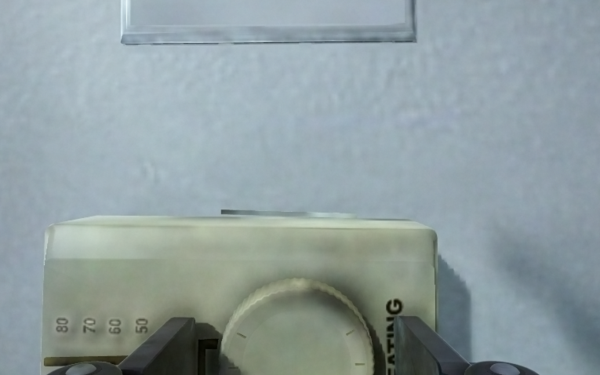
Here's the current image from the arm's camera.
pixel (492, 282) distance from viewpoint (cm) = 15.2
measured depth of pixel (487, 168) (cm) = 15.4
pixel (214, 71) distance from lens (cm) = 15.4
pixel (584, 59) ↔ pixel (487, 168) distance (cm) = 5.8
pixel (227, 7) range from camera (cm) = 15.1
